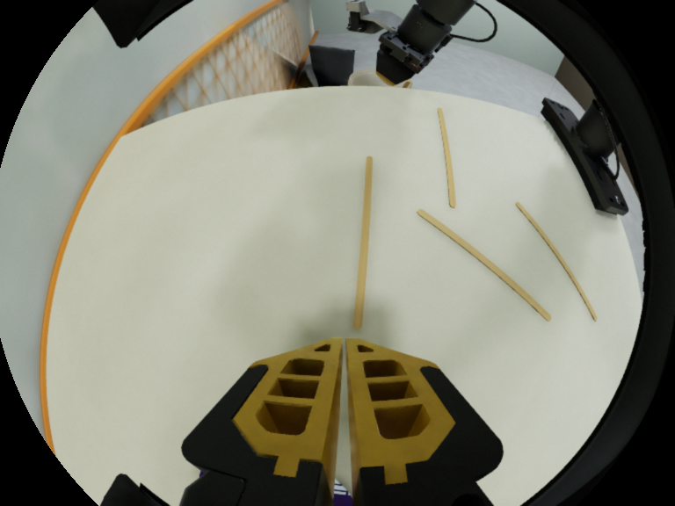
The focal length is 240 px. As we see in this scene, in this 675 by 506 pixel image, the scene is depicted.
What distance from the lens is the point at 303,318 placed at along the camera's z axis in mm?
147

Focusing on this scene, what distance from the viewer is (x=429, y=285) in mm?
149

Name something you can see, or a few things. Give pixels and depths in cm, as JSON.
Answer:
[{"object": "wooden stick", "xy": [357, 311], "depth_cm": 14.4}]

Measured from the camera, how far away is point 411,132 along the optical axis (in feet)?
0.669

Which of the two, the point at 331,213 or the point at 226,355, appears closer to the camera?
the point at 226,355

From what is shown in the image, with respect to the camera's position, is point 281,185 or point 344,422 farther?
point 281,185

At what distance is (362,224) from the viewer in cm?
16.7

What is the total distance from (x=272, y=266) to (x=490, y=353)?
0.162 meters

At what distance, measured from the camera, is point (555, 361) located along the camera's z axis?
0.116m

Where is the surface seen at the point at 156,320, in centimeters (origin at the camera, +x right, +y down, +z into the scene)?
(-14.7, 5.5, 15.0)

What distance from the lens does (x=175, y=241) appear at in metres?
0.176

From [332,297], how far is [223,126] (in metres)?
0.234

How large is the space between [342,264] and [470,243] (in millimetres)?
96

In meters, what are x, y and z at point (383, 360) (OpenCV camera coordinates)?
(0.014, 0.032, 0.066)

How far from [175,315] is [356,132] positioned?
22.4 centimetres

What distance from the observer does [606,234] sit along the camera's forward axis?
148 mm

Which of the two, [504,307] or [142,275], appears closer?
[504,307]

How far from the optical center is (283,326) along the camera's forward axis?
0.145m
